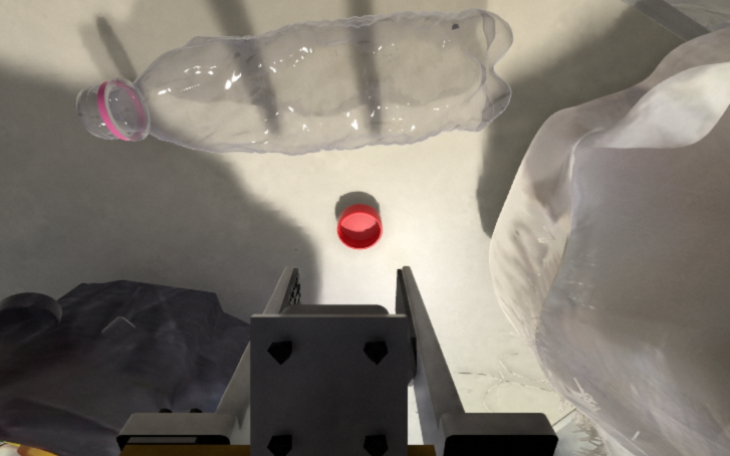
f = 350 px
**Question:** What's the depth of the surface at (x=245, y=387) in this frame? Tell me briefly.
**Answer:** About 0.103 m from the camera.

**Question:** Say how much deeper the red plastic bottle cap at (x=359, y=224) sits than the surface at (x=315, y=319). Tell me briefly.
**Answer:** Looks like 0.183 m.

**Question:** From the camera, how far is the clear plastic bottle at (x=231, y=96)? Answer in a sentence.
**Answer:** It's about 0.151 m away.

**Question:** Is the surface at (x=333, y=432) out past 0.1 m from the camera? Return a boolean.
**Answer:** False

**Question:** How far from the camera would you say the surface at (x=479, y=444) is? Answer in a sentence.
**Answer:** That's 0.086 m.

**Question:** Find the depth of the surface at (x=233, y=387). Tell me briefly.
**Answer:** About 0.103 m from the camera.

